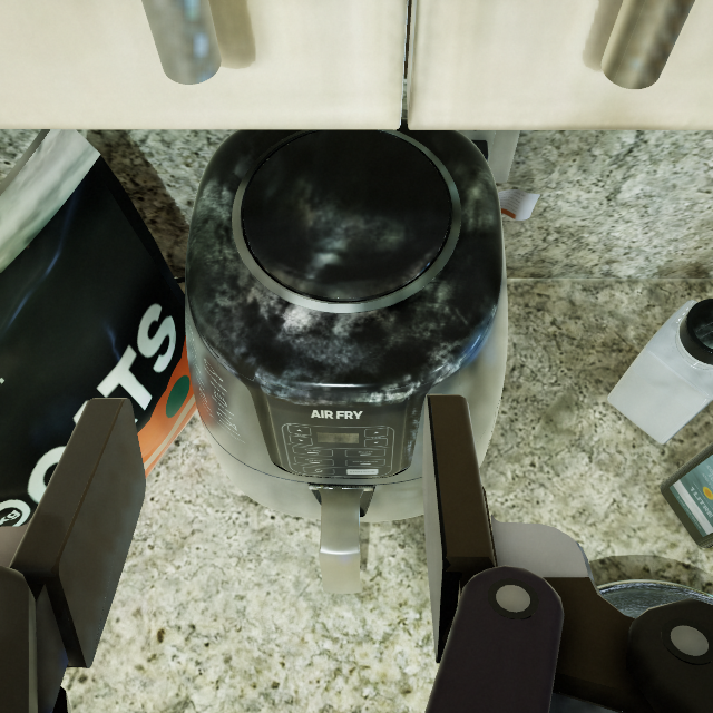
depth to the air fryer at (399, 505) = 66.2 centimeters
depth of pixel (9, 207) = 51.8 centimeters
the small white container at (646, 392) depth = 73.7 centimeters
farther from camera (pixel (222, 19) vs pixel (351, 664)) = pixel (351, 664)
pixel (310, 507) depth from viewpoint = 67.2 centimeters
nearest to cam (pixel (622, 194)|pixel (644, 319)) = pixel (622, 194)
